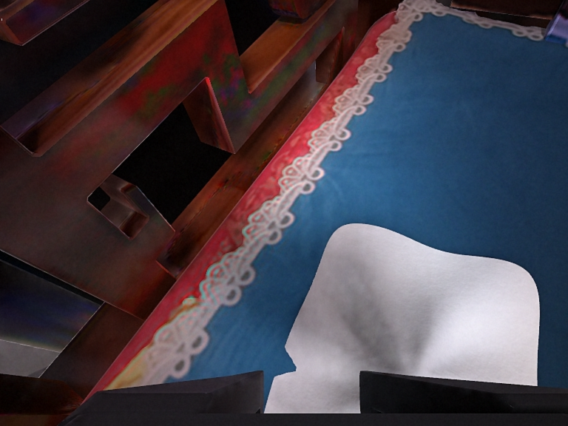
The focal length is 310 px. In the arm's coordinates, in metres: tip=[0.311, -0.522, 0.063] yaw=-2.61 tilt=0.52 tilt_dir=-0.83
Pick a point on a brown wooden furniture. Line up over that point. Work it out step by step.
Brown wooden furniture: pixel (61, 225)
Spot straight below the gripper: (317, 397)
Error right in the picture ~ -0.106 m
Error up in the picture ~ 0.064 m
Picture right, in the arm's axes = (cos(yaw), sin(yaw)) = (cos(-2.61), sin(-2.61)) = (-0.862, -0.507)
Picture up, in the arm's axes = (-sin(yaw), cos(yaw)) = (0.507, -0.862)
Move = error right * picture right + error up * picture up = -0.106 * (-0.862, -0.507) + 0.064 * (0.507, -0.862) = (0.124, -0.001) m
New position = tip + move = (0.311, -0.522) + (0.124, -0.001) = (0.435, -0.523) m
Length of the move = sqrt(0.124**2 + (-0.001)**2) = 0.124 m
Lined up already (within 0.02 m)? 0.124 >= 0.02, so no
